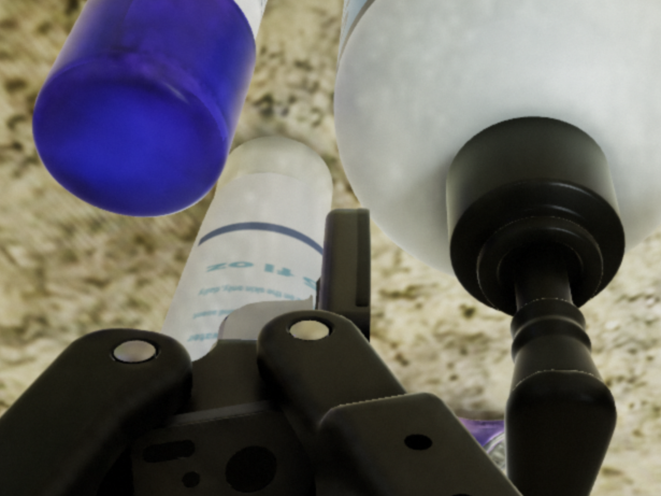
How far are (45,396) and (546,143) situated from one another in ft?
0.296

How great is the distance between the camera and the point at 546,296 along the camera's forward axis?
0.509 feet

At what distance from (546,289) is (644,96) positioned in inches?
1.61

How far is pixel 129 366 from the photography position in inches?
4.59

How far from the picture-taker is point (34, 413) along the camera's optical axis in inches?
4.25

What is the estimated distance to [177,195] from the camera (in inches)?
7.92

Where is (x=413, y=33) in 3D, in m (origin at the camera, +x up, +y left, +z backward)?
(0.035, -0.013, -0.179)

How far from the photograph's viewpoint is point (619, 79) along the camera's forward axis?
0.174 meters

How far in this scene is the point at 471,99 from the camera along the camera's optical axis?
175mm

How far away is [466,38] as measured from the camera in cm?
17.4

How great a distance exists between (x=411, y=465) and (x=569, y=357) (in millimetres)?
54

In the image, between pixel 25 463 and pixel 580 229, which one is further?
pixel 580 229

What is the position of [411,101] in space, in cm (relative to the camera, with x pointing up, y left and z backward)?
(2.4, -1.3, -17.9)

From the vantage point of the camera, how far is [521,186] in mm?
162

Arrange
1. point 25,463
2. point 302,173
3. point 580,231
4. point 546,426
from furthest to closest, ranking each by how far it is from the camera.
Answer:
point 302,173, point 580,231, point 546,426, point 25,463

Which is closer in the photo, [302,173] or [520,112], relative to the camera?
[520,112]

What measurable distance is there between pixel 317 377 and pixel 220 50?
0.334 feet

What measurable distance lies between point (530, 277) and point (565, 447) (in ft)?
0.091

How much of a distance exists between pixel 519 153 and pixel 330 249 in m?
0.036

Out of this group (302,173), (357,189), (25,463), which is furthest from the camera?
(302,173)

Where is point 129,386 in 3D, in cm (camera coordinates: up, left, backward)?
(-1.4, 2.0, -11.3)

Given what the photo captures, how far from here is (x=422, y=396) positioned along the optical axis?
0.104m

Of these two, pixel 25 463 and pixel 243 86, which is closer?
pixel 25 463
